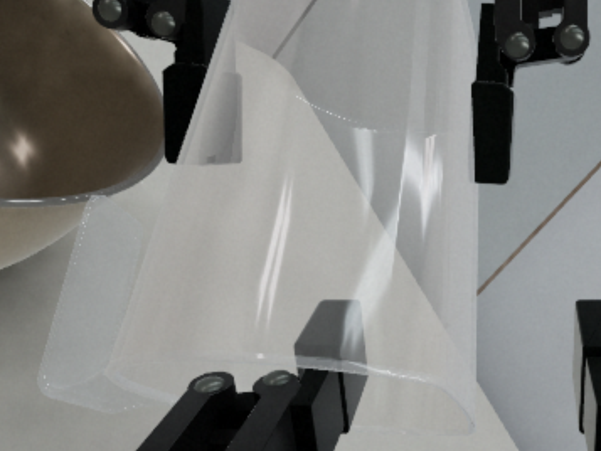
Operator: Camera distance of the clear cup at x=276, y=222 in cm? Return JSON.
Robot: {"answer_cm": 10.1}
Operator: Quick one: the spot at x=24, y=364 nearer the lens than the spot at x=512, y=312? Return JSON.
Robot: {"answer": true}
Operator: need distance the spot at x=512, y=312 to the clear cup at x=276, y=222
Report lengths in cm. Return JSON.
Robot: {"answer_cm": 45.7}
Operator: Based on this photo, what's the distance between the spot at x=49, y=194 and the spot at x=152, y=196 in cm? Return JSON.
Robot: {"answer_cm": 9.3}
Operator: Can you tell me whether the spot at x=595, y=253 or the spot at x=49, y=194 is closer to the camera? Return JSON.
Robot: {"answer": "spot at x=49, y=194"}
